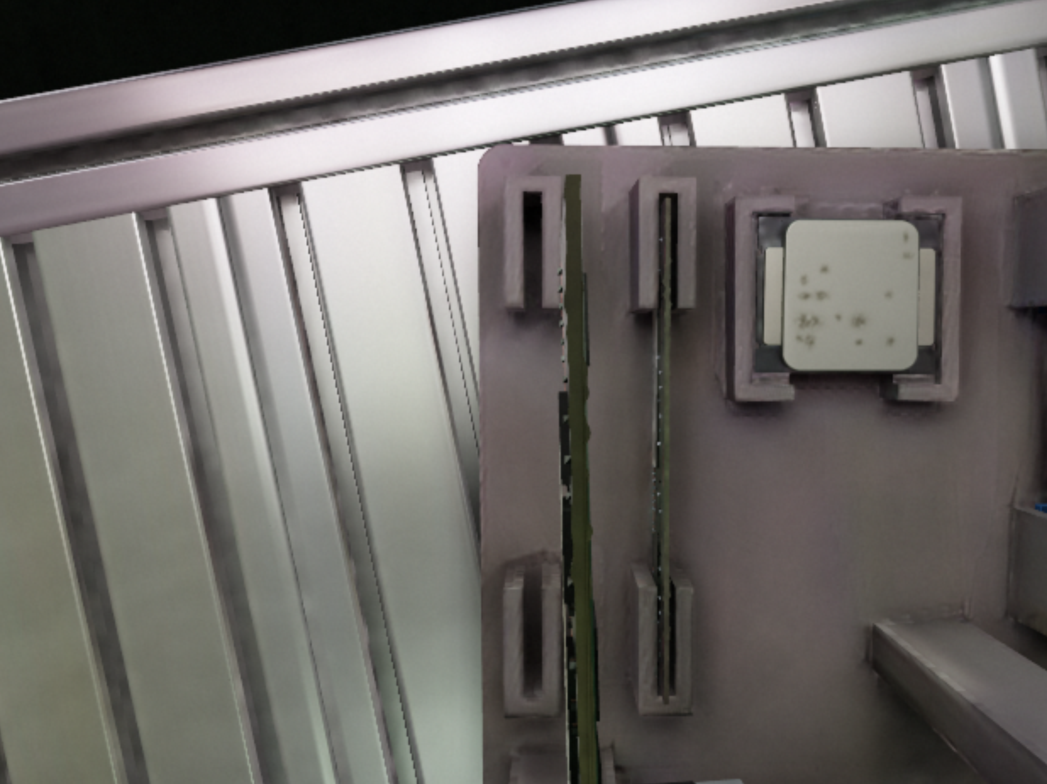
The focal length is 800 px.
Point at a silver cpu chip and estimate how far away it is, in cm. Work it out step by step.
Position in the image: (881, 302)
Opposite edges: (756, 295), (938, 295)
Size in the image = 938 − 756 = 182 px
True size ≈ 5.3 cm
Depth = focal length × true size / size in the image = 800 × 5.3 / 182 = 23.3 cm
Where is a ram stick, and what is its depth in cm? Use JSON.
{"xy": [587, 762], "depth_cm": 6.8}
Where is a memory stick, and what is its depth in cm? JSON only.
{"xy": [663, 346], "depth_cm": 21.3}
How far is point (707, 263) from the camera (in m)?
0.239
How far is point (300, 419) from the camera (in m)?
0.242
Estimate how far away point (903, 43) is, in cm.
24.7
